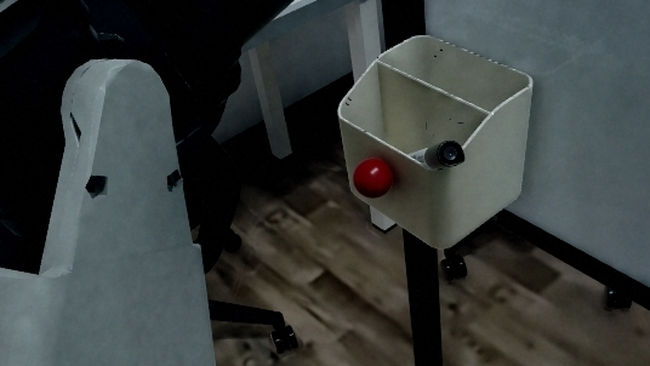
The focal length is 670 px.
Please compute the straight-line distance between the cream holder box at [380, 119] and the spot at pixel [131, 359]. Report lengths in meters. My estimate is 0.404 m.
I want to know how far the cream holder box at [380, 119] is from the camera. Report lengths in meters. I'd estimate 0.567 m.
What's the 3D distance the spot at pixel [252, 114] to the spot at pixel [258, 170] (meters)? About 0.185 m.
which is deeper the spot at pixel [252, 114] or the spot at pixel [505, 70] It's the spot at pixel [252, 114].
